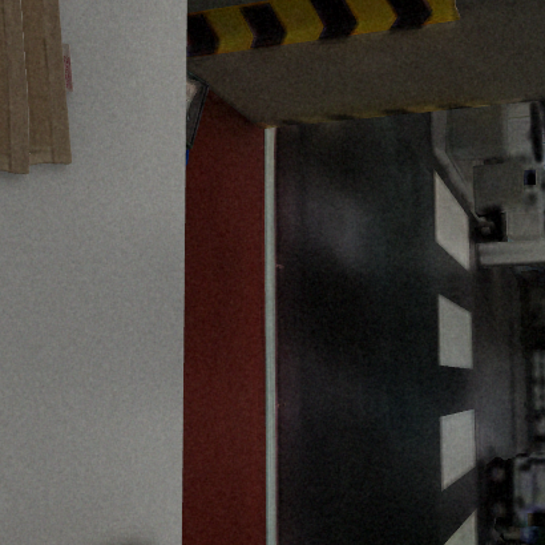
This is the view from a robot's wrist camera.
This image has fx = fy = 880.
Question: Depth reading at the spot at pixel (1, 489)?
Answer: The range from the camera to the spot at pixel (1, 489) is 44.2 cm.

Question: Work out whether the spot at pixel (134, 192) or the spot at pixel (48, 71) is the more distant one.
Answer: In terms of distance to the camera, between the spot at pixel (134, 192) and the spot at pixel (48, 71) the larger belongs to the spot at pixel (134, 192).

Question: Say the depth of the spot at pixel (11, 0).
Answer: The distance from the camera to the spot at pixel (11, 0) is 46.3 cm.

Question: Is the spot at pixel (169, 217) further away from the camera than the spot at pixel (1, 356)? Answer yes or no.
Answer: yes

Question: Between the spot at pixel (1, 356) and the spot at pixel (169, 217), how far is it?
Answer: The direct distance between the spot at pixel (169, 217) and the spot at pixel (1, 356) works out to 20.5 cm.

